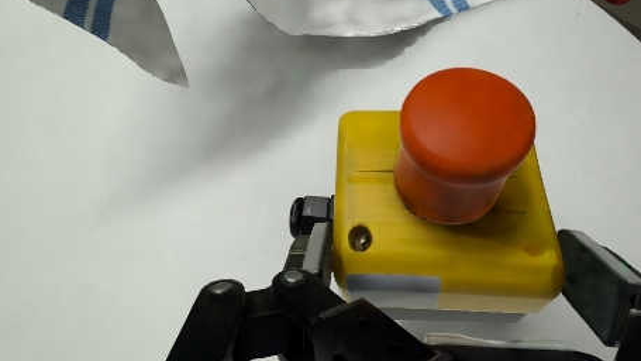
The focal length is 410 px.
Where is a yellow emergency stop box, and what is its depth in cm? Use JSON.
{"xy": [461, 220], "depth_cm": 13.0}
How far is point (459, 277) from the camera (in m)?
0.135
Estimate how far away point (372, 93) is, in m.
0.313
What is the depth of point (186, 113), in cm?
34.6
